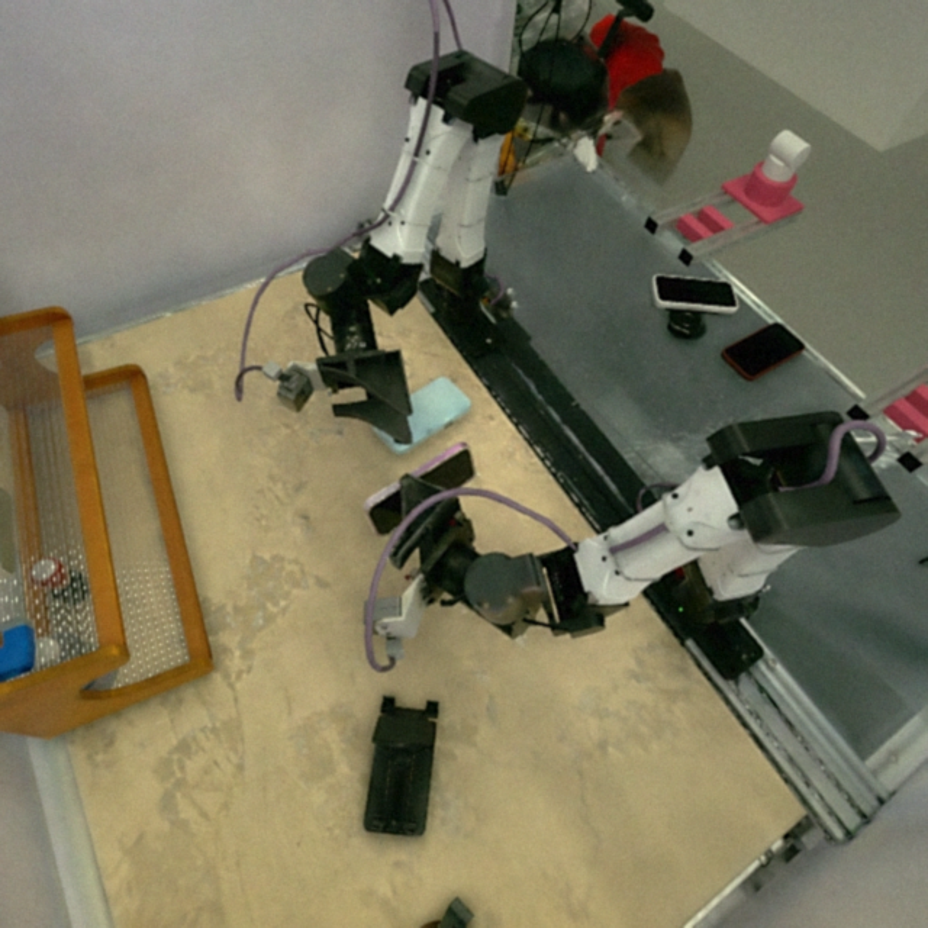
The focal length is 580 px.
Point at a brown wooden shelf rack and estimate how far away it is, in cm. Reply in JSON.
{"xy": [93, 603], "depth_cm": 59.3}
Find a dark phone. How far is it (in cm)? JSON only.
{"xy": [740, 358], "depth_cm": 101.2}
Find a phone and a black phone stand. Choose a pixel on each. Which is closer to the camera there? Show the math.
Phone: pixel (696, 287), depth ≈ 107.1 cm
Black phone stand: pixel (395, 772), depth ≈ 62.3 cm
Compare the depths: 62.3 < 107.1
Closer to the camera: black phone stand
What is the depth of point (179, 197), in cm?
92.3
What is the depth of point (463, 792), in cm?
67.0
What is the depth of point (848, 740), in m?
0.722
